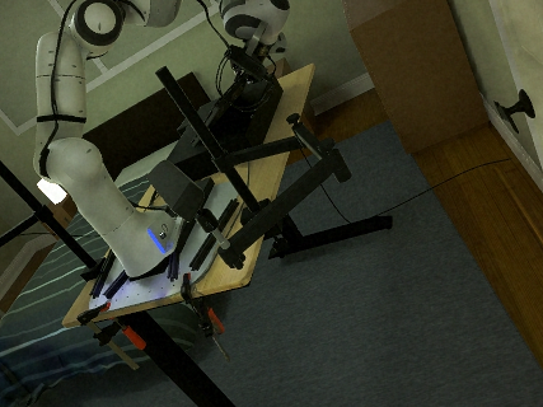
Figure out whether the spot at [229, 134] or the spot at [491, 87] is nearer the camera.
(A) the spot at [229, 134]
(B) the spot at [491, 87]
(A)
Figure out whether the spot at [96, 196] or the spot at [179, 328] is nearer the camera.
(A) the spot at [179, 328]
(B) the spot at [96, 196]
(B)
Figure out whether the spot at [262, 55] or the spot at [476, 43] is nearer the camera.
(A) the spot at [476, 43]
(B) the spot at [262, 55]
(B)
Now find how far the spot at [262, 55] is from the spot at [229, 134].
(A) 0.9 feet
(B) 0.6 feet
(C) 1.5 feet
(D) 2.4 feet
(A)
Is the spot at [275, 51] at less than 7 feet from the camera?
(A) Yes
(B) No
(A)
